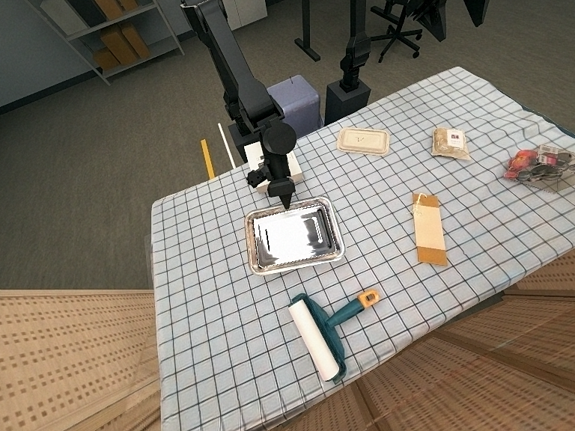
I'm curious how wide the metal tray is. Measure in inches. Approx. 6.6 inches.
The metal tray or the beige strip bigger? The metal tray.
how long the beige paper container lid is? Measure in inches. Approx. 7.2 inches.
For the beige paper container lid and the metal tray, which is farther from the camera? The beige paper container lid.
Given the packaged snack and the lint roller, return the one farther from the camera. The packaged snack.
